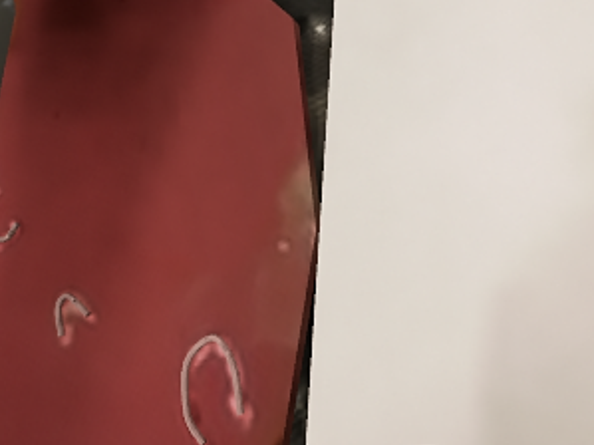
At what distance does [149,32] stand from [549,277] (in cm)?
17.7

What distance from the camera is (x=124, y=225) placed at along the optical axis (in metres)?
0.227

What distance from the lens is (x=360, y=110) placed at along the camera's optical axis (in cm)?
19.6

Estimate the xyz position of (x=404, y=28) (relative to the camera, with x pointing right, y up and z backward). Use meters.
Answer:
(0.038, 0.068, -0.194)

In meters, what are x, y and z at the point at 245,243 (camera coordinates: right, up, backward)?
(-0.016, -0.007, -0.207)

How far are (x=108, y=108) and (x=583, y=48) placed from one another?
17.8 centimetres

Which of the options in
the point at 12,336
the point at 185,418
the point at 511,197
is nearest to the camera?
the point at 511,197

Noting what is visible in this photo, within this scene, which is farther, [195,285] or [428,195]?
[195,285]

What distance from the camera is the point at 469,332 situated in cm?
17.2

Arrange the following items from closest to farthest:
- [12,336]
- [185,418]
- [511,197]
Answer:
[511,197] < [185,418] < [12,336]

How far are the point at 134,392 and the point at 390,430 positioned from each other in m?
0.090

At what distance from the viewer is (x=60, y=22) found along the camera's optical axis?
255 mm

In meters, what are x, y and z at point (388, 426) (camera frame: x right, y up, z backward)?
(0.029, -0.061, -0.178)

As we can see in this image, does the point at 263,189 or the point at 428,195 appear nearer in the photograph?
the point at 428,195

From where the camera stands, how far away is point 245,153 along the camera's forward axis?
0.212 m

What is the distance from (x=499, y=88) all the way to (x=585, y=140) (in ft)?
0.106

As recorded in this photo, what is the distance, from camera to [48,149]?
246 mm

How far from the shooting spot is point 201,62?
0.739 ft

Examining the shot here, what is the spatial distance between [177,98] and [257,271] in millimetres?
75

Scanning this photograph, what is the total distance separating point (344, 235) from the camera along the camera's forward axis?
0.192m

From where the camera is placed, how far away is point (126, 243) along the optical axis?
0.739 ft

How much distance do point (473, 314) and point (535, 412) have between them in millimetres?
32
